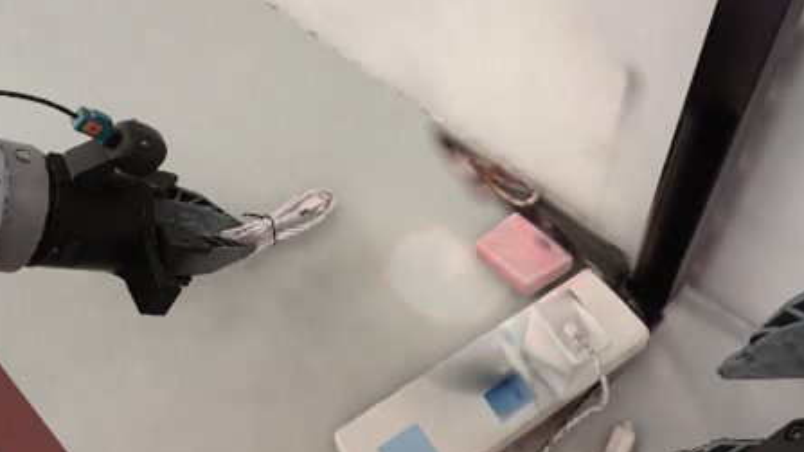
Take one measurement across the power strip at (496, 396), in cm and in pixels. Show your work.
Real size ≈ 6.7 cm
Endpoints: (464, 348), (522, 435)
Size in pixels = √((522 − 464)² + (435 − 348)²) = 105 px
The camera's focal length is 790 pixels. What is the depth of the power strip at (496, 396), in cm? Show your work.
Distance = focal length × real size ÷ size in pixels = 790 × 6.7 ÷ 105 = 50.4 cm
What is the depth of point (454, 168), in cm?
66.1
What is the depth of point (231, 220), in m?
0.583
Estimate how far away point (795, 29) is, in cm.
39.8
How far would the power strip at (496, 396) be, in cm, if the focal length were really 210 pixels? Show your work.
Distance = focal length × real size ÷ size in pixels = 210 × 6.7 ÷ 105 = 13.4 cm
